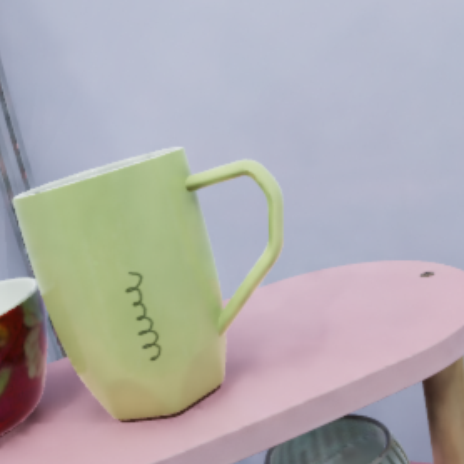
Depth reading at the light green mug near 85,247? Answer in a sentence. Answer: The distance from the camera to the light green mug near 85,247 is 25.1 cm.
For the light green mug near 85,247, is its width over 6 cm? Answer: Yes.
